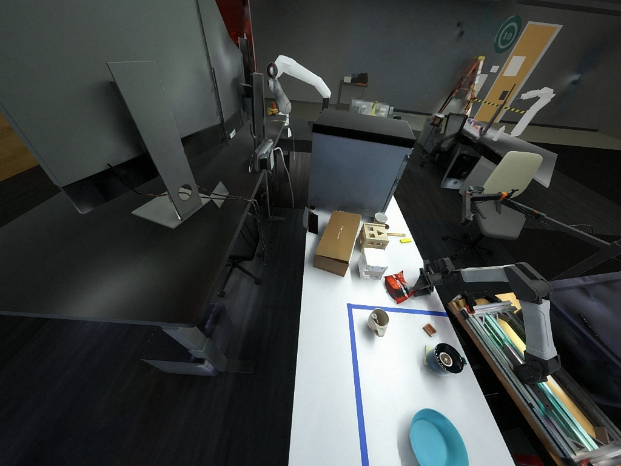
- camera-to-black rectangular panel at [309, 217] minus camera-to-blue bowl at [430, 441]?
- 754 mm.
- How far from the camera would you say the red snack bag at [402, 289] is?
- 1015 mm.
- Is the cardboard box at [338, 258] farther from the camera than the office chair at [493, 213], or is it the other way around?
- The office chair.
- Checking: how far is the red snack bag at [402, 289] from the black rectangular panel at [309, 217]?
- 755 mm.
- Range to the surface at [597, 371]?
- 696 mm.
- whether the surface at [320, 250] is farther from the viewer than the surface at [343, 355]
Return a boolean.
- True
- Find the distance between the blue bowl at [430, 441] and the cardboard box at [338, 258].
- 735 mm.
